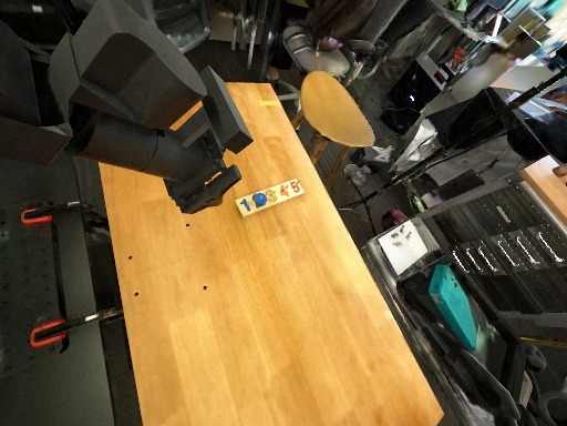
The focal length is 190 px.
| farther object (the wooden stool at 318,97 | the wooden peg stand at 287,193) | the wooden stool |
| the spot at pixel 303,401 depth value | 41 cm |
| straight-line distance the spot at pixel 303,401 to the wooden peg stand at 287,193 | 50 cm |
